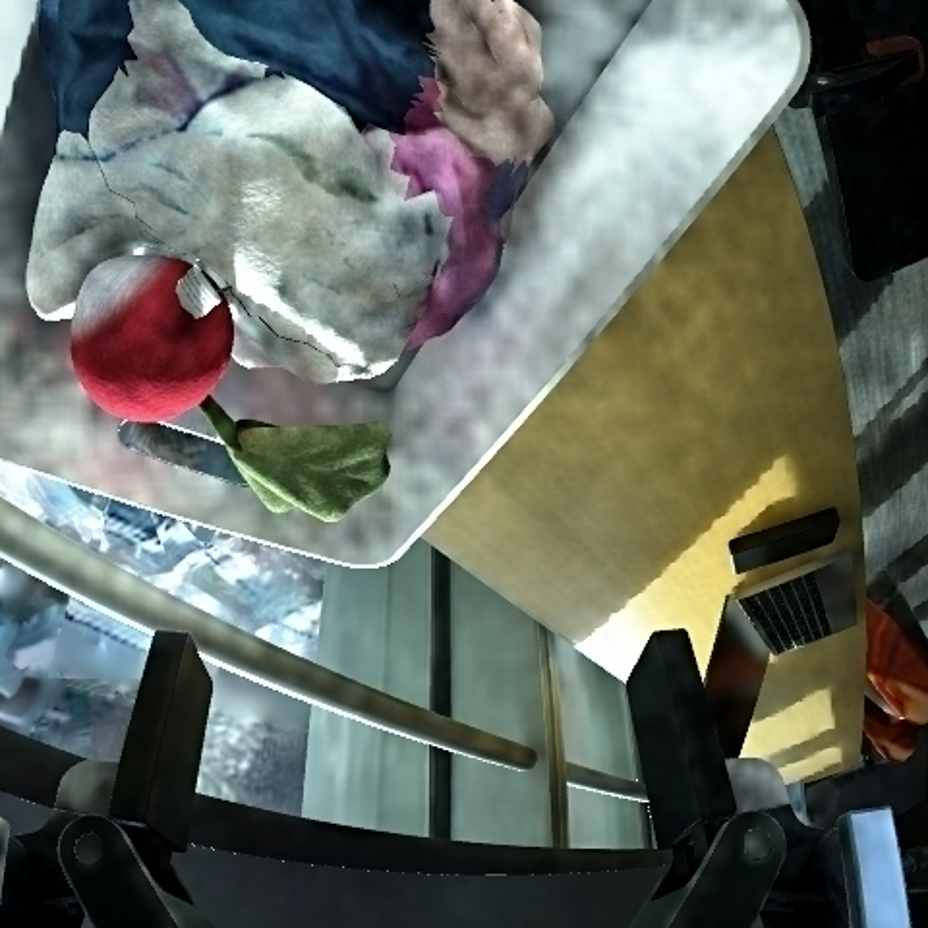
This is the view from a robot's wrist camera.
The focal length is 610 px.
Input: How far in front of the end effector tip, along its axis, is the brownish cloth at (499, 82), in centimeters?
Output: Along where the gripper points, the separation between its tips and the brownish cloth at (499, 82) is 23.5 centimeters.
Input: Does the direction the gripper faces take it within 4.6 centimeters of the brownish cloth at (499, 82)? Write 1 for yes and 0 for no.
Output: 0
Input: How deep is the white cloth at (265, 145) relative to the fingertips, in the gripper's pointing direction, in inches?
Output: For the fingertips to be even with the white cloth at (265, 145), the arm must advance 5.9 inches.
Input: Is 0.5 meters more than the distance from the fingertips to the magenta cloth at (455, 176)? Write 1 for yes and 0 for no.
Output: 1
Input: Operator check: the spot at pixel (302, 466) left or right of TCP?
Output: Relative to the gripper, the spot at pixel (302, 466) is on the left.
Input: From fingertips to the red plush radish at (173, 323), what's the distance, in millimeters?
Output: Measured at the fingertips, my distance to the red plush radish at (173, 323) is 158 millimeters.
